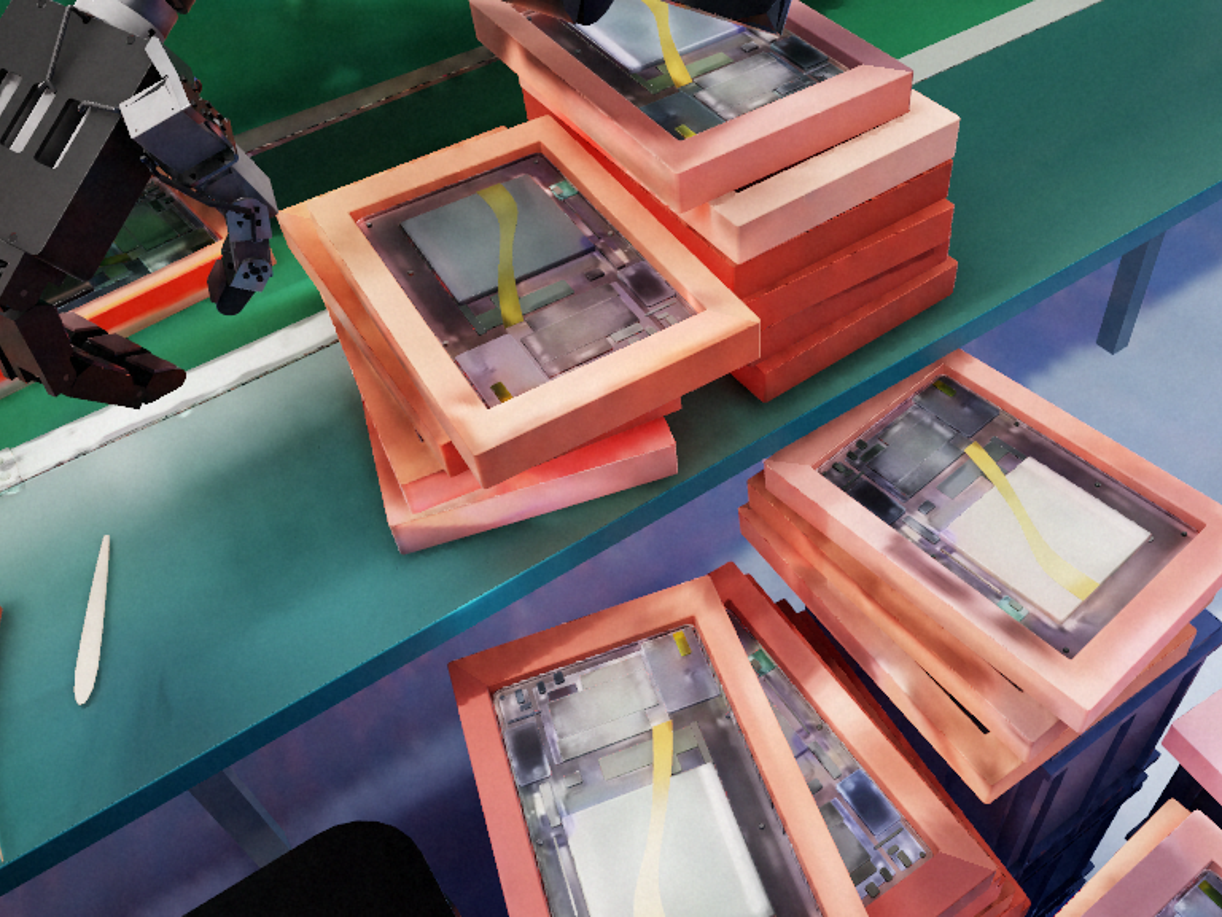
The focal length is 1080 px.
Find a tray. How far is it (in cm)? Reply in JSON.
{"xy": [591, 413], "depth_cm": 71.1}
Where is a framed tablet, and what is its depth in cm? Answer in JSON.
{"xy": [611, 838], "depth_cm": 75.0}
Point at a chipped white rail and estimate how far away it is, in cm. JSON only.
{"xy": [311, 339], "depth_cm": 96.8}
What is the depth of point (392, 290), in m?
0.787
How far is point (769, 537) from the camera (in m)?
0.952
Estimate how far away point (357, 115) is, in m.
1.230
